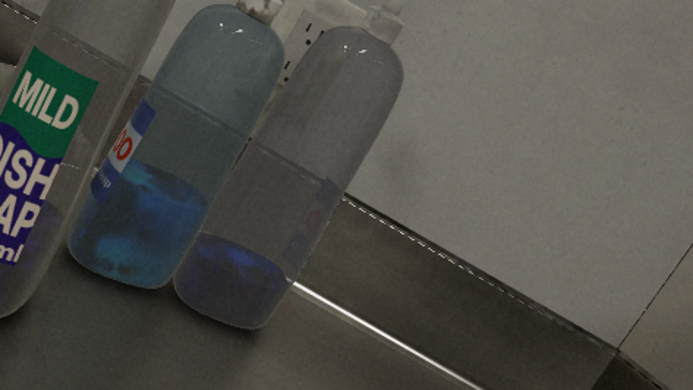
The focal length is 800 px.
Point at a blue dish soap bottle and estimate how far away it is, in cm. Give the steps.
Location: (157, 191)
Opposite edges: (129, 120), (228, 173)
Span in pixels = sqrt((228 - 129)^2 + (173 - 120)^2) = 112 px
Actual span ≈ 7.7 cm
Depth = focal length * actual span / span in pixels = 800 * 7.7 / 112 = 55.0 cm
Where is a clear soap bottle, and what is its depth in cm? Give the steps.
Location: (63, 79)
Opposite edges: (6, 89), (108, 137)
Span in pixels = sqrt((108 - 6)^2 + (137 - 89)^2) = 113 px
Actual span ≈ 6.2 cm
Depth = focal length * actual span / span in pixels = 800 * 6.2 / 113 = 43.9 cm
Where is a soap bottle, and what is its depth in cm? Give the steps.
Location: (333, 112)
Opposite edges: (257, 129), (351, 181)
Span in pixels = sqrt((351 - 257)^2 + (181 - 129)^2) = 107 px
Actual span ≈ 7.7 cm
Depth = focal length * actual span / span in pixels = 800 * 7.7 / 107 = 57.6 cm
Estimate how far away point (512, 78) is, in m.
0.68
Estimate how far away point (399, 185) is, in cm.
70.0
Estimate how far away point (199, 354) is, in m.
0.53
